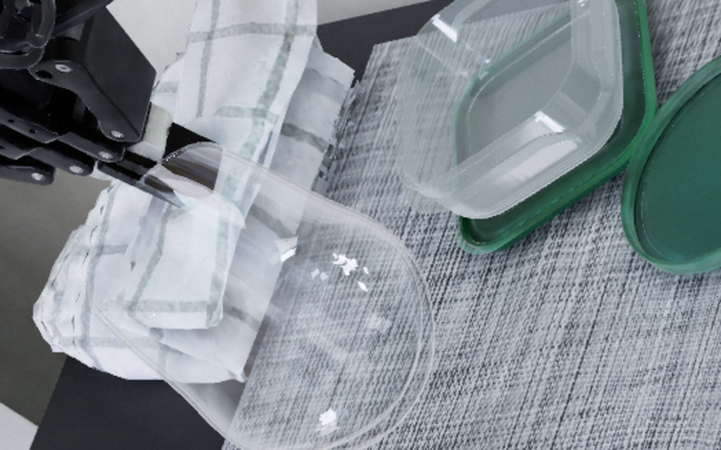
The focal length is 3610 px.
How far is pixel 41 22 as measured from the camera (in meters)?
1.18

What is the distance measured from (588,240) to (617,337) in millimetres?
51

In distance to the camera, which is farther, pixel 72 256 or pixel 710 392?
pixel 72 256

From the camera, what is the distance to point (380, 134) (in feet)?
4.41

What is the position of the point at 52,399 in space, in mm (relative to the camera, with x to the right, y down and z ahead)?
(-121, 69, 1420)

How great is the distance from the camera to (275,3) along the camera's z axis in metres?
1.32

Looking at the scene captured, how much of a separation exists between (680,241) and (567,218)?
0.222 feet

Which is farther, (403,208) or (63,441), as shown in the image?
(63,441)

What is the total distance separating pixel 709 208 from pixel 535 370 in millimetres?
82

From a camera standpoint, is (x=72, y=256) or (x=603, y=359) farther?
(x=72, y=256)

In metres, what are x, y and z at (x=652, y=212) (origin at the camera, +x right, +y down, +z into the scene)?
(0.096, -0.004, 1.191)

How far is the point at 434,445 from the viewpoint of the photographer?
1.22m

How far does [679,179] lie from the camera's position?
1.19m

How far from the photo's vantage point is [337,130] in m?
1.36

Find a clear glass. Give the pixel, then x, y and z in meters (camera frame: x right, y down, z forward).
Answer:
(252,262), at (-0.035, 0.012, 1.174)

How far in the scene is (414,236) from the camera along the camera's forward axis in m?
1.29

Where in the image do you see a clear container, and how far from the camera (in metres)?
(491, 86), 1.289 metres

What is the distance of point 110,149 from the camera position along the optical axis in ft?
4.16

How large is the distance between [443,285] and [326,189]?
102mm
